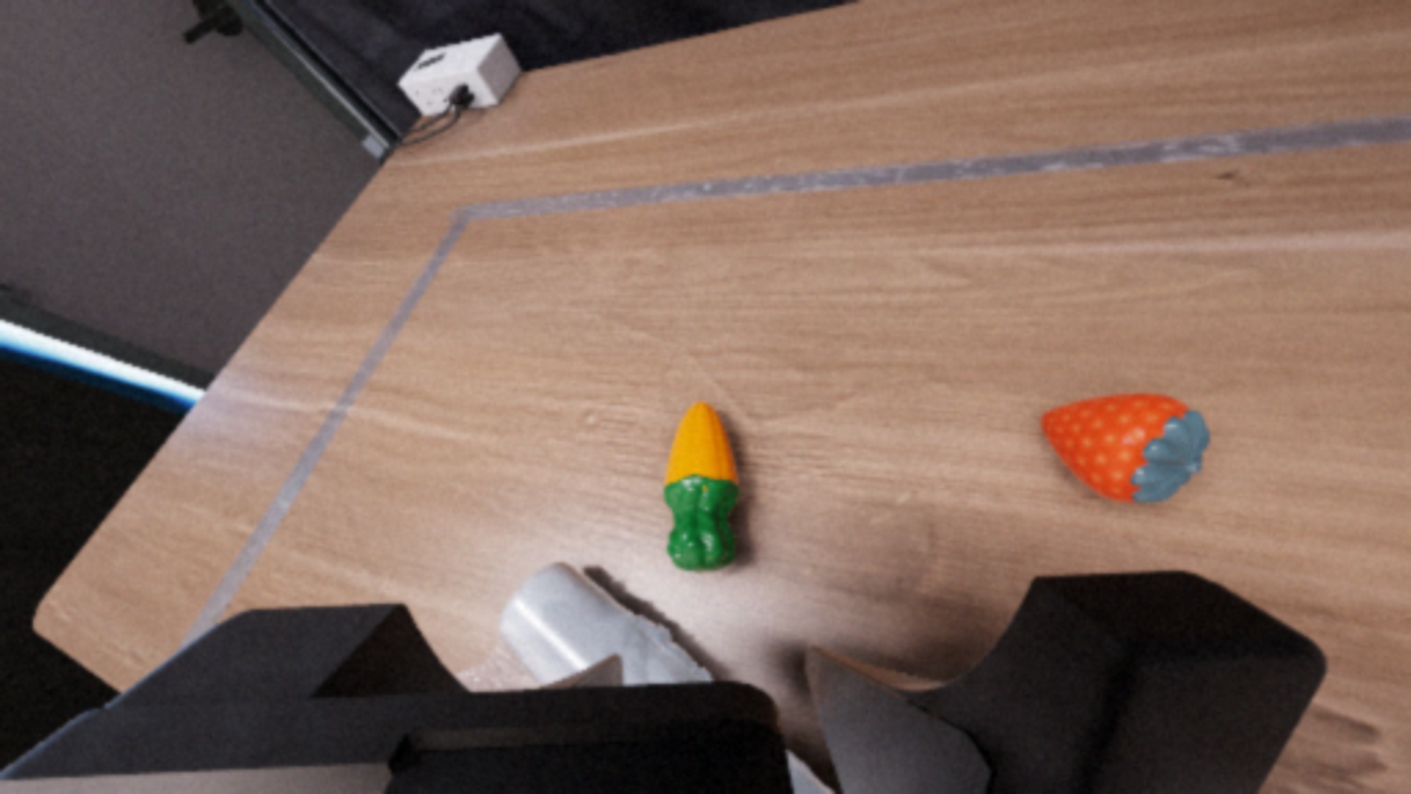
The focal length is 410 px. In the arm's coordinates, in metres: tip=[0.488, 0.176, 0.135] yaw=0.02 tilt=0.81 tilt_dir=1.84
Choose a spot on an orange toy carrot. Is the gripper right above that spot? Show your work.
Orange toy carrot: pixel (695, 448)
Going straight down, the gripper lands at: (747, 643)
Error right in the picture: about -0.013 m
Error up in the picture: about 0.089 m
Picture right, in the arm's axes = (cos(yaw), sin(yaw)) = (cos(0.02), sin(0.02)) = (1.000, 0.020)
Picture up, in the arm's axes = (-sin(yaw), cos(yaw)) = (-0.020, 1.000)
Move = error right * picture right + error up * picture up = -0.013 * (1.000, 0.020) + 0.089 * (-0.020, 1.000) = (-0.015, 0.089) m
New position = tip + move = (0.488, 0.176) + (-0.015, 0.089) = (0.473, 0.265) m
Length of the move = sqrt((-0.015)^2 + 0.089^2) = 0.090 m
Lined up (within 0.02 m)? 0.090 >= 0.02, so no
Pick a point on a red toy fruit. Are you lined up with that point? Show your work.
Red toy fruit: pixel (1109, 453)
Going straight down, the gripper lands at: (747, 643)
Error right in the picture: about 0.156 m
Error up in the picture: about 0.064 m
Picture right, in the arm's axes = (cos(yaw), sin(yaw)) = (cos(0.02), sin(0.02)) = (1.000, 0.020)
Picture up, in the arm's axes = (-sin(yaw), cos(yaw)) = (-0.020, 1.000)
Move = error right * picture right + error up * picture up = 0.156 * (1.000, 0.020) + 0.064 * (-0.020, 1.000) = (0.155, 0.067) m
New position = tip + move = (0.488, 0.176) + (0.155, 0.067) = (0.643, 0.243) m
Length of the move = sqrt(0.155^2 + 0.067^2) = 0.169 m
Lined up (within 0.02 m)? 0.169 >= 0.02, so no
